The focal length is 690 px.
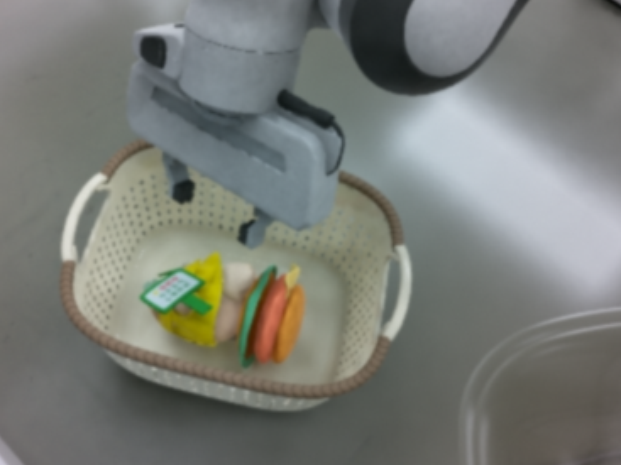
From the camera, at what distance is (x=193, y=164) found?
0.554 meters

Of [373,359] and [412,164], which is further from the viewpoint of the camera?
[412,164]

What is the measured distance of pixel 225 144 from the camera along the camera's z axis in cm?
52.6

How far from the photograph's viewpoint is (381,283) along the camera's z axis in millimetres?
649

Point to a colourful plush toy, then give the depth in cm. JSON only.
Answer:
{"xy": [212, 289], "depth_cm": 63.1}

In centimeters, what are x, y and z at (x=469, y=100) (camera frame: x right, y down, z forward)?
(21.0, -17.5, 93.0)

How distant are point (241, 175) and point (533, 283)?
0.433 m

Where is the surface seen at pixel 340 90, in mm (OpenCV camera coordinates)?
(40, -187, 912)

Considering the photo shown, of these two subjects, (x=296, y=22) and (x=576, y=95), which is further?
(x=576, y=95)

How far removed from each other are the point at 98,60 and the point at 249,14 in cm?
50.0

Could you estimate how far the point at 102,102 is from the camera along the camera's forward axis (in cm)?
85.6

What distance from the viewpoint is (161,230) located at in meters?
0.770

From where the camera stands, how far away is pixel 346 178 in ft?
2.186

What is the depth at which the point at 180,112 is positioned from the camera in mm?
547

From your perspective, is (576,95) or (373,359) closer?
(373,359)

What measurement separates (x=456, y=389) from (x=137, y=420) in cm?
33.2

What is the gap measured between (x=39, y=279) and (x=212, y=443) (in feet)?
0.855

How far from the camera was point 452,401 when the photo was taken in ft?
2.402
